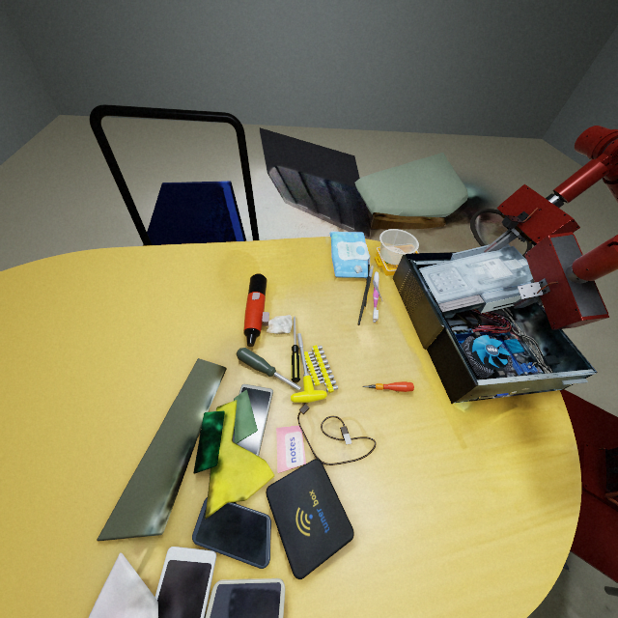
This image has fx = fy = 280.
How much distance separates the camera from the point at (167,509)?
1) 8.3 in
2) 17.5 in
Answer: 2
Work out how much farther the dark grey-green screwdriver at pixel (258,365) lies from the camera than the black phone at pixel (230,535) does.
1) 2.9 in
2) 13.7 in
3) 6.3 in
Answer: 3
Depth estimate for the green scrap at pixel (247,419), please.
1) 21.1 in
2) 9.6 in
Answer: 1
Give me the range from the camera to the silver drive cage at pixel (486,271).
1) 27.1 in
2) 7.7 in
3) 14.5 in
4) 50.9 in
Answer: 1
